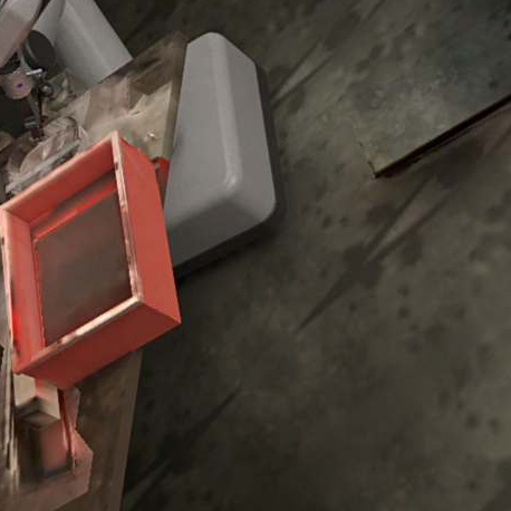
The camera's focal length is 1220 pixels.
Do you know how wide the red crate is? I need it in centimetres. Just the number.
=> 33
Along the viewing direction, how far away is the red crate? I need it in centimetres. Just the number.
=> 226
